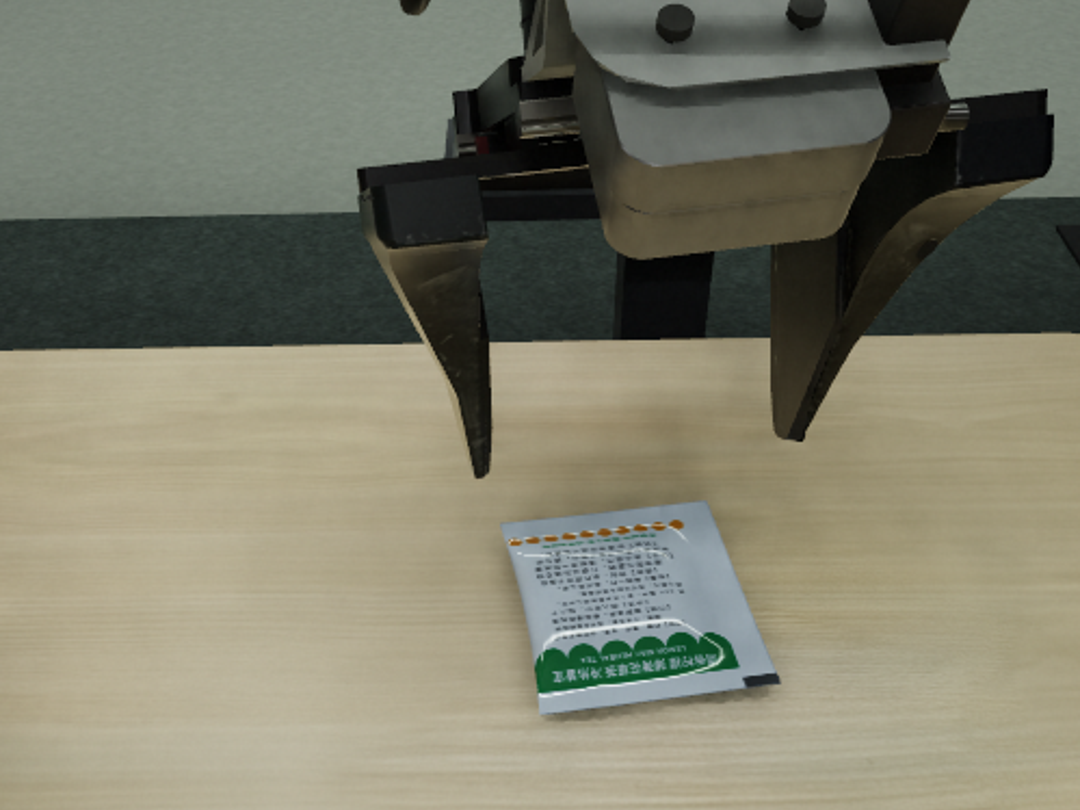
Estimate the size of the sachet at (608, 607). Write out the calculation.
True size: about 6.7 cm
Edge pixels: (525, 619), (742, 589)
Size in pixels = sqrt((742 - 525)^2 + (619 - 589)^2) = 219 px
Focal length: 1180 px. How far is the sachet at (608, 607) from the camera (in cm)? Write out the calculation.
Depth = focal length * true size / size in pixels = 1180 * 6.7 / 219 = 36.1 cm
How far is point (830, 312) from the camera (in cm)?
29.7
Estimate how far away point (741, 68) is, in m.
0.174
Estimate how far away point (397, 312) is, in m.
1.696
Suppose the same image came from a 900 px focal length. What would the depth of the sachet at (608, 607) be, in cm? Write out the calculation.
Depth = focal length * true size / size in pixels = 900 * 6.7 / 219 = 27.5 cm
